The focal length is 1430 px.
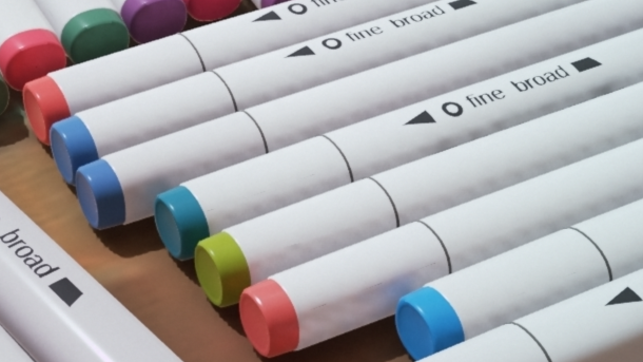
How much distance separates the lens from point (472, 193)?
0.275m

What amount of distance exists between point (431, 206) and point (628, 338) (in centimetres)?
4.6

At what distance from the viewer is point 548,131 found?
0.935 ft

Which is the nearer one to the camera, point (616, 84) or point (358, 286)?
point (358, 286)

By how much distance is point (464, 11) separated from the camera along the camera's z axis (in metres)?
0.319

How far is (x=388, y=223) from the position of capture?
26.7cm

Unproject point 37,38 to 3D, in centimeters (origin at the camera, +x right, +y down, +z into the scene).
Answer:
(-6.1, -3.1, 30.5)

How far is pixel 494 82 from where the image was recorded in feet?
0.976

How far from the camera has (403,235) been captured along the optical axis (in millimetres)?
259

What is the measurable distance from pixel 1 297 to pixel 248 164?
2.53 inches

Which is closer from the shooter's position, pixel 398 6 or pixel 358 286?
pixel 358 286

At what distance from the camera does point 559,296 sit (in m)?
0.254

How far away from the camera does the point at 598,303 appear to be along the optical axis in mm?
248

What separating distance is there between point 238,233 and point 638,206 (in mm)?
74

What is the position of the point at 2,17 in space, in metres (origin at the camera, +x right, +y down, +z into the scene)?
(-0.070, -0.036, 0.311)

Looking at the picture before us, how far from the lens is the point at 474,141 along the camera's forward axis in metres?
0.283

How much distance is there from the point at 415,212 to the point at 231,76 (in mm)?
52

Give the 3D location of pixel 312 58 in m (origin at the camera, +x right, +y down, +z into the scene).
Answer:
(-0.002, -0.026, 0.302)

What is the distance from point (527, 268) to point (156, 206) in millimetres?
70

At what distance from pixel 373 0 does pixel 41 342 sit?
13.3 cm
